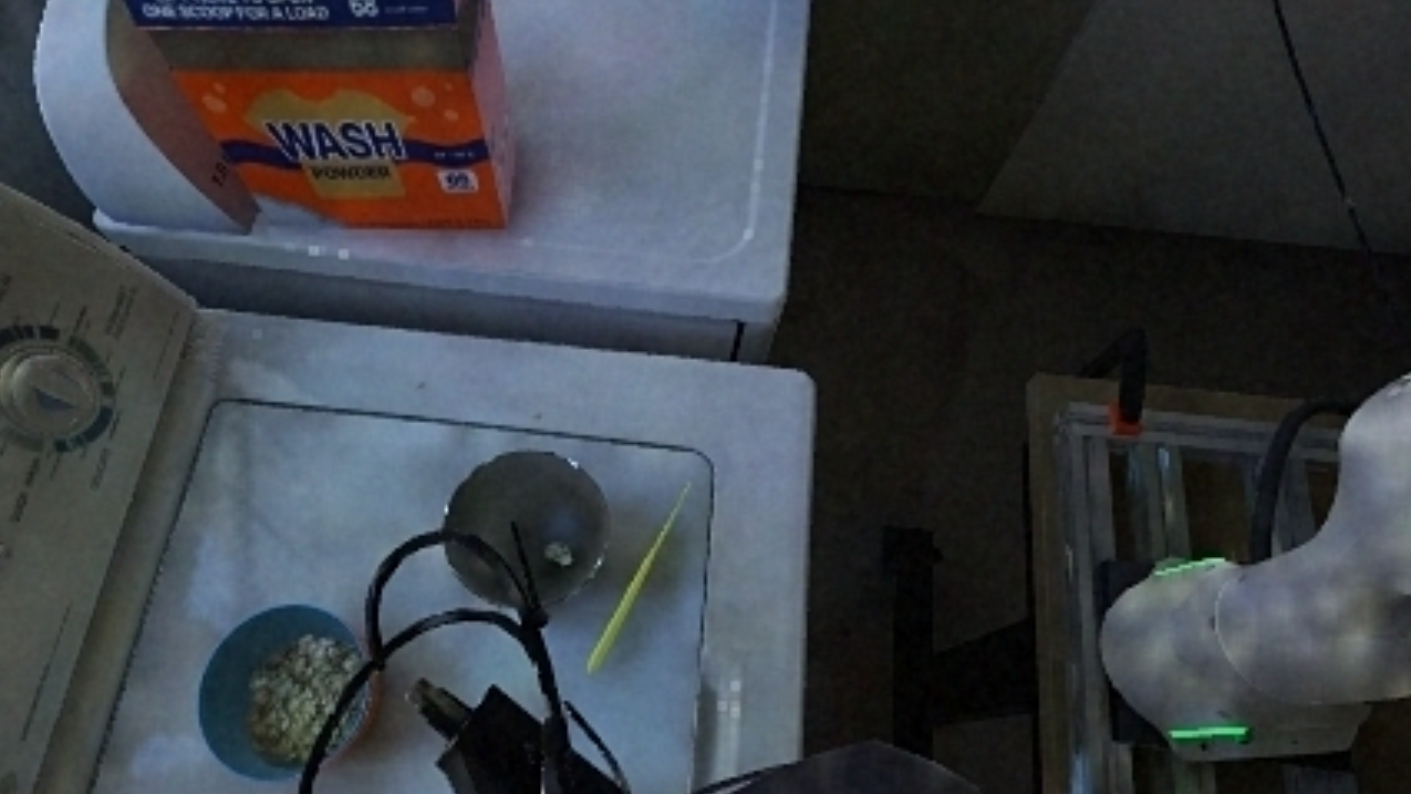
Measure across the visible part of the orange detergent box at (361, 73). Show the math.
Real size: about 24.9 cm
Edge pixels: (170, 73), (503, 73)
Size in pixels = 503 - 170 = 333 px
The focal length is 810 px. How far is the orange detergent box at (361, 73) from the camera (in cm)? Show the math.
Depth = focal length * real size / size in pixels = 810 * 24.9 / 333 = 60.6 cm
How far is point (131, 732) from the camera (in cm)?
61.0
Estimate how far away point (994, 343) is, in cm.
173.2
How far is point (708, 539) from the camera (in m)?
0.661
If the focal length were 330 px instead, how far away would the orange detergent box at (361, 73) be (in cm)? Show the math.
Depth = focal length * real size / size in pixels = 330 * 24.9 / 333 = 24.7 cm
